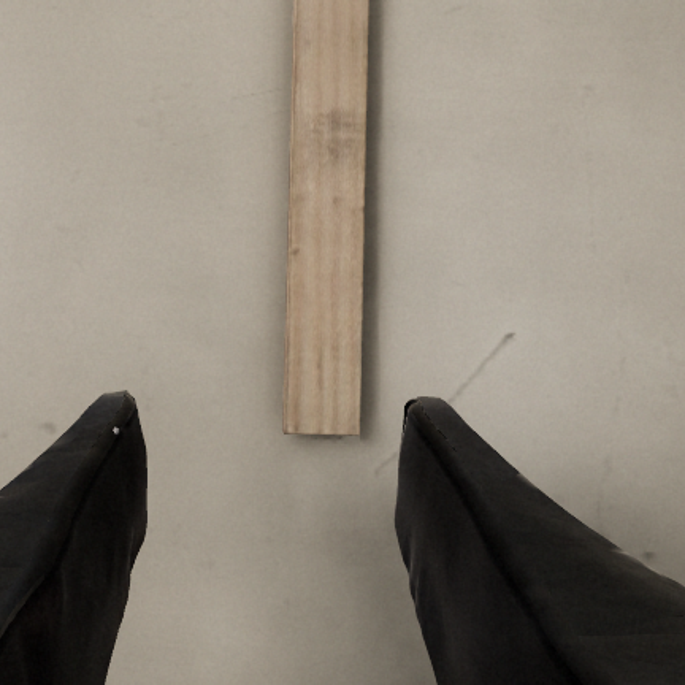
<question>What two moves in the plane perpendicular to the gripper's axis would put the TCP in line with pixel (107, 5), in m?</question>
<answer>It's 0.041 meters left and 0.056 meters up in the gripper's frame.</answer>
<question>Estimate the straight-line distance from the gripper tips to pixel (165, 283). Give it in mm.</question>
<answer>Around 72 millimeters, I'd say.</answer>
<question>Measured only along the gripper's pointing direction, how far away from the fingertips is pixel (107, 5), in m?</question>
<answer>Close to 0.103 meters.</answer>
